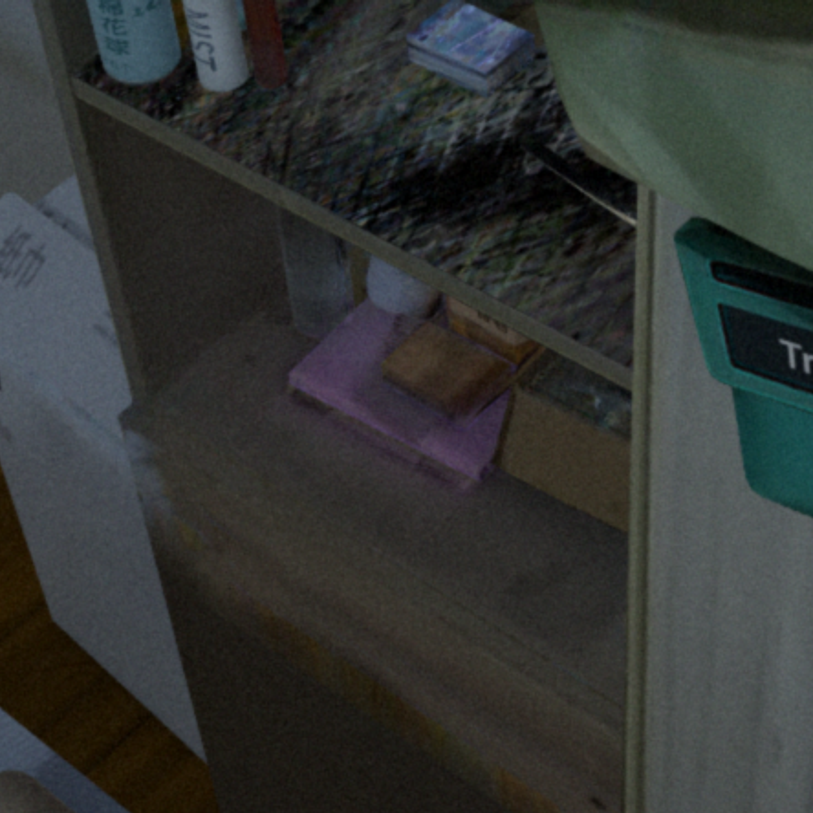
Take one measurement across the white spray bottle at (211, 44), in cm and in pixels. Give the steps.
Real span ≈ 3.0 cm
Edges: (192, 48), (241, 39)
Span in the image = sqrt((241 - 192)^2 + (48 - 39)^2) = 50 px
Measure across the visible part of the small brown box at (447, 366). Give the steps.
Real span ≈ 5.9 cm
Edges: (425, 406), (463, 339)
Span in the image = sqrt((463 - 425)^2 + (406 - 339)^2) = 77 px
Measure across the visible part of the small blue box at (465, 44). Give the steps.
Real span ≈ 6.8 cm
Edges: (421, 22), (519, 71)
Span in the image = sqrt((519 - 421)^2 + (71 - 22)^2) = 110 px
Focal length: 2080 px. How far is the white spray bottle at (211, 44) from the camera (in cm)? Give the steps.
Distance = focal length * real span / span in the image = 2080 * 3.0 / 50 = 124.8 cm
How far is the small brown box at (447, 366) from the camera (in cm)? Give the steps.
Distance = focal length * real span / span in the image = 2080 * 5.9 / 77 = 159.4 cm
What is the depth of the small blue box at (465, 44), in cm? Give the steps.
Distance = focal length * real span / span in the image = 2080 * 6.8 / 110 = 128.6 cm
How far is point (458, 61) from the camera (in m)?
1.251
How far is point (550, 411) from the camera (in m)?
1.406
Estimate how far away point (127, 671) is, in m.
2.082
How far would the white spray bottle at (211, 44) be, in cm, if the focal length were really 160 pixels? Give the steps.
Distance = focal length * real span / span in the image = 160 * 3.0 / 50 = 9.6 cm
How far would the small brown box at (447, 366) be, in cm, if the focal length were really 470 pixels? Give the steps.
Distance = focal length * real span / span in the image = 470 * 5.9 / 77 = 36.0 cm
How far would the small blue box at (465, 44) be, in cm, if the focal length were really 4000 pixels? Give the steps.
Distance = focal length * real span / span in the image = 4000 * 6.8 / 110 = 247.3 cm
